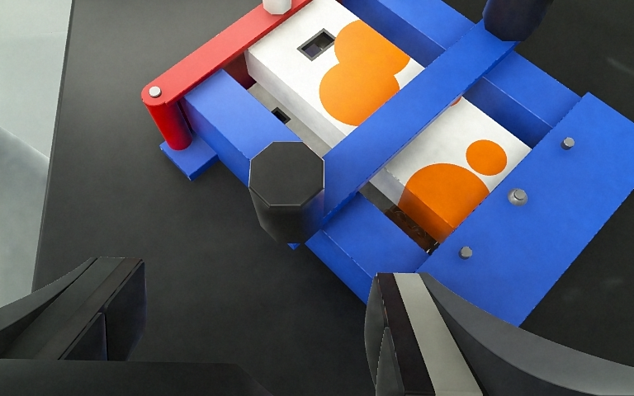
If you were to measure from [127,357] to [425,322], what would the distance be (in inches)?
2.42

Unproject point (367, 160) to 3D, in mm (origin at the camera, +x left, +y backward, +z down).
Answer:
(-19, -177, -14)

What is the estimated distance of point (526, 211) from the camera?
171 mm

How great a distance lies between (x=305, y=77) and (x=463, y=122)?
68 mm

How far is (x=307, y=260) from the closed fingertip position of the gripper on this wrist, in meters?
0.099

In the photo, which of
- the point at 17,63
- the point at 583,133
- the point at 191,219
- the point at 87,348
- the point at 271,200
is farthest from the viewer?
the point at 17,63

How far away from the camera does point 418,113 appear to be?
0.185 m

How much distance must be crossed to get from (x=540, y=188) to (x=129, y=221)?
0.174m

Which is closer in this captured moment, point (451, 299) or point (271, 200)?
point (451, 299)

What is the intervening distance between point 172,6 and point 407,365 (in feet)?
0.847

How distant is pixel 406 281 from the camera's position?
0.102m

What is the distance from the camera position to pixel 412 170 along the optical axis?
18.2 cm

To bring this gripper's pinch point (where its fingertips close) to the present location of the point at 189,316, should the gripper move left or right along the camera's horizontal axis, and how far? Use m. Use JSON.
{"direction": "left", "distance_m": 0.040}

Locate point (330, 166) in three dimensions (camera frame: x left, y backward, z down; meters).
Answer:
(-0.005, -0.176, -0.012)

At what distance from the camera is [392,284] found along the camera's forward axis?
0.330ft

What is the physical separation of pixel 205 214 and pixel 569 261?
0.492ft

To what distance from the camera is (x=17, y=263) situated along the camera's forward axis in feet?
1.778

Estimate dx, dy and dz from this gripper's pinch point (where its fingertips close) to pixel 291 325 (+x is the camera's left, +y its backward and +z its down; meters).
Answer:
(-0.003, -0.087, 0.029)

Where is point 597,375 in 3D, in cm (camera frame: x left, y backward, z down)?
(-3.2, -5.3, 2.0)

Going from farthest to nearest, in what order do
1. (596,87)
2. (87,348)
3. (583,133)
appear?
(596,87) > (583,133) > (87,348)

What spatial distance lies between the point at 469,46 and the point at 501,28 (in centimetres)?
1.4

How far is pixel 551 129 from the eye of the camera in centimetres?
18.5

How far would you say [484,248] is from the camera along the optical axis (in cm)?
16.5

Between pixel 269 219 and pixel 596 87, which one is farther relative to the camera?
pixel 596 87

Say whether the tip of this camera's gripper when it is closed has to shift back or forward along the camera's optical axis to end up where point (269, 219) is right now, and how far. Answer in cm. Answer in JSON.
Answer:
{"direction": "forward", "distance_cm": 3.4}

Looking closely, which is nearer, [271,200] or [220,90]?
[271,200]

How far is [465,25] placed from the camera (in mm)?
211
